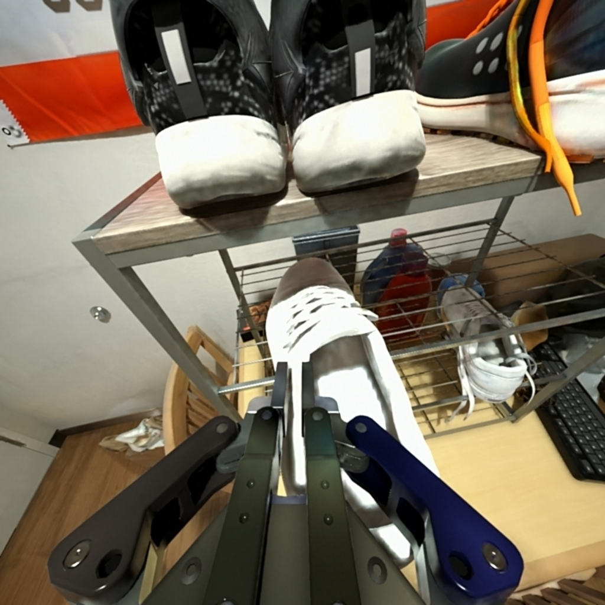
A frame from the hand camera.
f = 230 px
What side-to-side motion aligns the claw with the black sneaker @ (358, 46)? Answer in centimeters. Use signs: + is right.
2.9
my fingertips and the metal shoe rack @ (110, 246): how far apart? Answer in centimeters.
14.6
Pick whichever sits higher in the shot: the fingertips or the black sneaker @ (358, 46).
the black sneaker @ (358, 46)
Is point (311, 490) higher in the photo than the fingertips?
no
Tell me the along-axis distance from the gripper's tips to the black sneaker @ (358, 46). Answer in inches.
0.7
